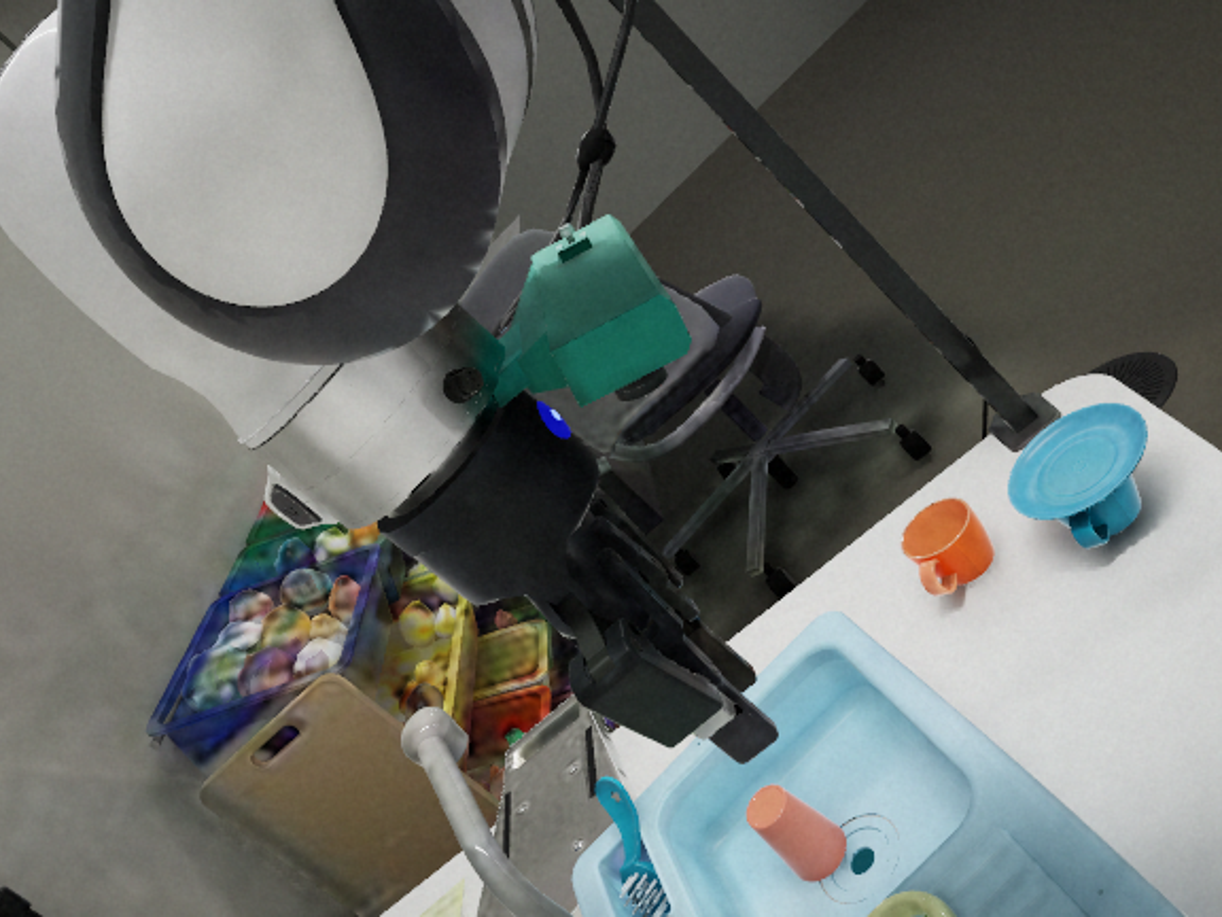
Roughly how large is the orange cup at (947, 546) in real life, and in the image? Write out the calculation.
Real span ≈ 6.6 cm
Edges: (925, 507), (969, 583)
Span in pixels = sqrt((969 - 925)^2 + (583 - 507)^2) = 88 px
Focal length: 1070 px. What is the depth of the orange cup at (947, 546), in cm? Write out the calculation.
Depth = focal length * real span / span in pixels = 1070 * 6.6 / 88 = 80.2 cm
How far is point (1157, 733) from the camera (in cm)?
59.9
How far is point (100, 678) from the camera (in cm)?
159.4
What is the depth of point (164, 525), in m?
1.98
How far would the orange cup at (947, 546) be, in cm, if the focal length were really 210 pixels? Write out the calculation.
Depth = focal length * real span / span in pixels = 210 * 6.6 / 88 = 15.8 cm
